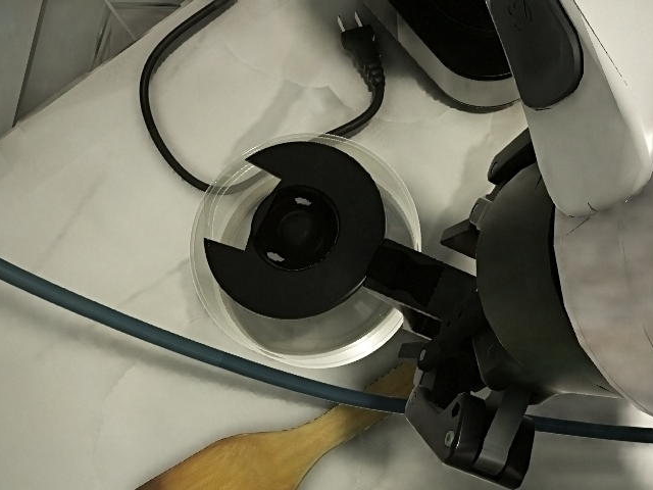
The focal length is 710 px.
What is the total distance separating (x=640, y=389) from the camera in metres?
0.145

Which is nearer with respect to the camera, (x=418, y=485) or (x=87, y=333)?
(x=418, y=485)

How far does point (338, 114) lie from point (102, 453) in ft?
0.859

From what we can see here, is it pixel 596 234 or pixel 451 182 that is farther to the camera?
pixel 451 182

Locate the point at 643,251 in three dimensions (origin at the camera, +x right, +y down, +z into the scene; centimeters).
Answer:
(5.7, 0.1, 12.7)

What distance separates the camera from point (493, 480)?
228 mm

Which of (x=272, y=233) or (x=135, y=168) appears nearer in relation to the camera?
(x=272, y=233)

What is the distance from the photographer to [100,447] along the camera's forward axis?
1.424 ft

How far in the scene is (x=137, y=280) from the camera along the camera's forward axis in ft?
1.512

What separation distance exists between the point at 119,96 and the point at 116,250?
114 mm

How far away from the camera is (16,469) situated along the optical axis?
1.438 ft

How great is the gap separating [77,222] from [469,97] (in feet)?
0.892

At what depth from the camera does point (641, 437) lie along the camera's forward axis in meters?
0.360

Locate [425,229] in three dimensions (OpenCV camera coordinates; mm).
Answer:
(62, -10, 441)

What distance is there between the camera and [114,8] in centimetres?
47.6

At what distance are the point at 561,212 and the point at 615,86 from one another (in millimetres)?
34

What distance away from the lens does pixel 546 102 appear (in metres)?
0.148
